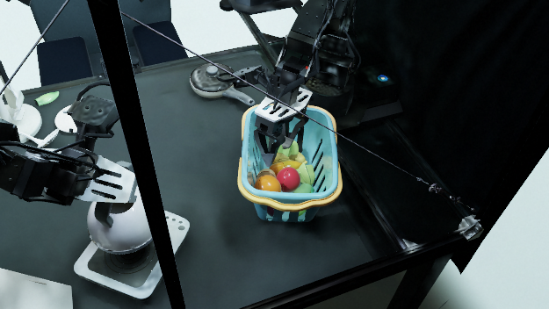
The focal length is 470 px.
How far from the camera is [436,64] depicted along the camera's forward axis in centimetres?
95.5

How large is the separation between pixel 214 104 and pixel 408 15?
501mm

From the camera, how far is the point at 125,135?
0.411m

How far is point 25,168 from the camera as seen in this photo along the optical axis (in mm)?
522

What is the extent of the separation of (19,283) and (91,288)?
0.139m

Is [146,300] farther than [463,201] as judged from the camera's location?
No

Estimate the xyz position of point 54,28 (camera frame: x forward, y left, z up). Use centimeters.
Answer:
(158.0, 74.7, 42.6)

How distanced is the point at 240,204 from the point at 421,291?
491 millimetres

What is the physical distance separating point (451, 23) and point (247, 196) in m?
0.503

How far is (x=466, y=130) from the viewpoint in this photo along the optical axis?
911 mm

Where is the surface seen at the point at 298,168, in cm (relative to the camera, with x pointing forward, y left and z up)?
(101.1, -5.0, -3.1)

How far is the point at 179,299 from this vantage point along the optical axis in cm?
66.5

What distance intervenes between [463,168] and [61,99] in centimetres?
95.3

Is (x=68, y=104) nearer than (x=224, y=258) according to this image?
No

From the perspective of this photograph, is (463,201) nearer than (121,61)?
No

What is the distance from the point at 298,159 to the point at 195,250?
298 millimetres

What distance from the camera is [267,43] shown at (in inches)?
52.71

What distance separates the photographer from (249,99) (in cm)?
114.8

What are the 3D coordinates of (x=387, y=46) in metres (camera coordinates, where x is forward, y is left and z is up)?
(1.159, -0.276, 0.263)

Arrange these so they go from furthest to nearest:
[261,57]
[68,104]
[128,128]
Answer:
[261,57] → [68,104] → [128,128]

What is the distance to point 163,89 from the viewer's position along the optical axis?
121.3 cm

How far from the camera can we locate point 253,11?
1.431m

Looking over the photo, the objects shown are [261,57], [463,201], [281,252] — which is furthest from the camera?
[261,57]
